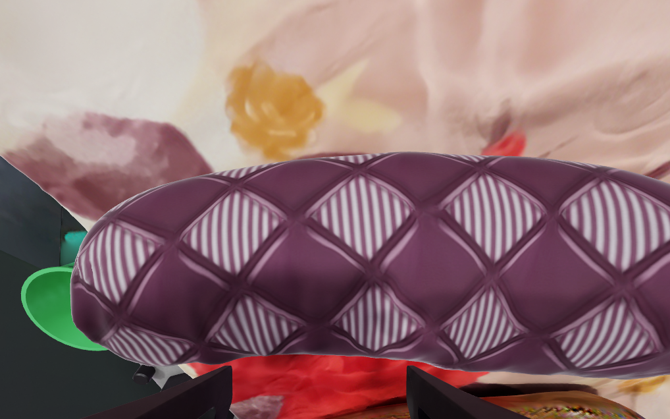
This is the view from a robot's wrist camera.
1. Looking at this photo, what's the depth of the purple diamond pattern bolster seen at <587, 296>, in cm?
16.0
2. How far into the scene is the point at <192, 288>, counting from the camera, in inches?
6.8
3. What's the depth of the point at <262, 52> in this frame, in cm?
22.9
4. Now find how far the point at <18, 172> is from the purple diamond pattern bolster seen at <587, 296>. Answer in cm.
112.1
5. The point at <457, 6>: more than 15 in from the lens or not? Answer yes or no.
No.
